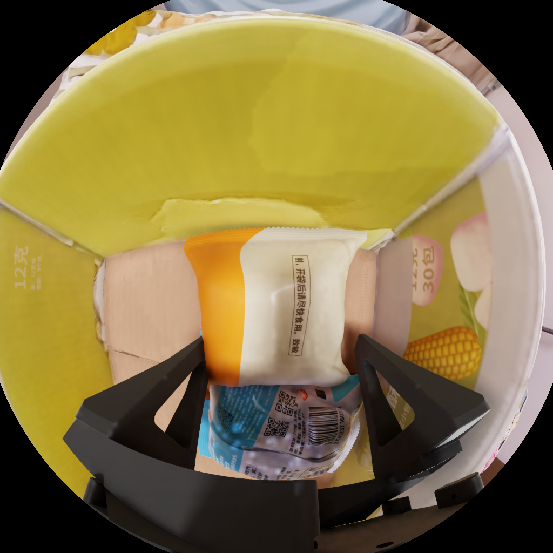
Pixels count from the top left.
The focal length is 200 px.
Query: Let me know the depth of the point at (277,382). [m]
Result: approx. 0.096 metres
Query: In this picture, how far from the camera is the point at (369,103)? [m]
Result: approx. 0.037 metres
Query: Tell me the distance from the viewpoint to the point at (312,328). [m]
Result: approx. 0.086 metres
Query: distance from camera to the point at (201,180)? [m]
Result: approx. 0.075 metres
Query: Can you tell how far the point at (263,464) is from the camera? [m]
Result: approx. 0.080 metres
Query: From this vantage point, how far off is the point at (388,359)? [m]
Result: approx. 0.071 metres
